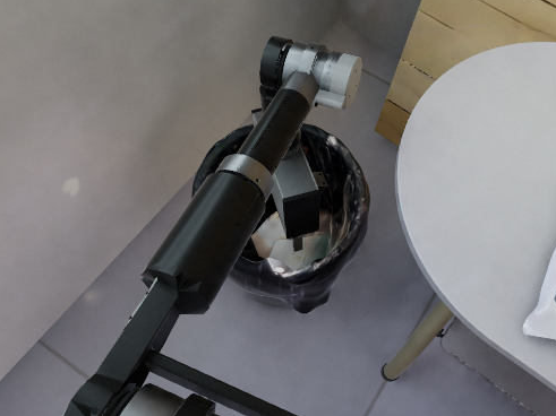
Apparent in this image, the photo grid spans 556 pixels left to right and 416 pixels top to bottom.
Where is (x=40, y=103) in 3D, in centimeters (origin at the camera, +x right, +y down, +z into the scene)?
(-25.7, -11.4, 56.9)

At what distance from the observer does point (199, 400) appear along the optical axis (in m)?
0.295

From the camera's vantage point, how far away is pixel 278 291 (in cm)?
64.9

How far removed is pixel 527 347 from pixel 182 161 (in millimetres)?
656

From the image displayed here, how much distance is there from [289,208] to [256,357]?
1.179 ft

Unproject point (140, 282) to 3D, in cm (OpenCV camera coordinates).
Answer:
(-23.8, 13.0, 89.3)

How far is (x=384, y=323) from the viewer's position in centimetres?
85.5

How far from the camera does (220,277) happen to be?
35.1 centimetres

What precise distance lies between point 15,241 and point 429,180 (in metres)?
0.521

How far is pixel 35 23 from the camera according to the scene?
507 millimetres

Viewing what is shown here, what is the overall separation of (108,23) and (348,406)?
2.131ft

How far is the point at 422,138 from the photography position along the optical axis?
1.721 ft

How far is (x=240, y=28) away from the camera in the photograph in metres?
0.820

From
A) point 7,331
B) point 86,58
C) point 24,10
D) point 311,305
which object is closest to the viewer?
point 24,10

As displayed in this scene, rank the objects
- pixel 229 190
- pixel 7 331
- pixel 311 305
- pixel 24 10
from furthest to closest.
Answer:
pixel 7 331 > pixel 311 305 > pixel 24 10 > pixel 229 190

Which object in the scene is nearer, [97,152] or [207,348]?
[97,152]

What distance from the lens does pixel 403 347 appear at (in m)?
0.743

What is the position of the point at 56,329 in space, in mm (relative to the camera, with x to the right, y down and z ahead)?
(-369, 204, 861)

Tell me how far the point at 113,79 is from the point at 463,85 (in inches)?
16.64

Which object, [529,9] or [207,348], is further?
[207,348]

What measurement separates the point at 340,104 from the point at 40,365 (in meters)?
0.679

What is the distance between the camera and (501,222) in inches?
19.03

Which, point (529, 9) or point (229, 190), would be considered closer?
point (229, 190)
